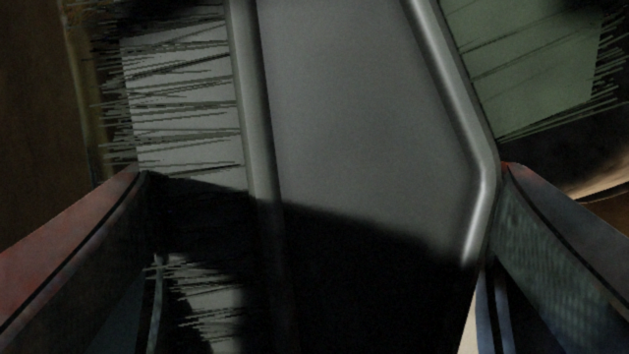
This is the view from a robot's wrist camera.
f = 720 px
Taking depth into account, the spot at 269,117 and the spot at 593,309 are 0.045m apart.
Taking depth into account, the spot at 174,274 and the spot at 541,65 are 0.054m apart.
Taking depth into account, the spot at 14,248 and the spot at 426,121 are 0.050m apart.
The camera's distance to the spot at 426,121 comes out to 0.090m.
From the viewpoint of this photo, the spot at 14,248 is 0.069m away.
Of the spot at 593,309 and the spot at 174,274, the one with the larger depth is the spot at 174,274.
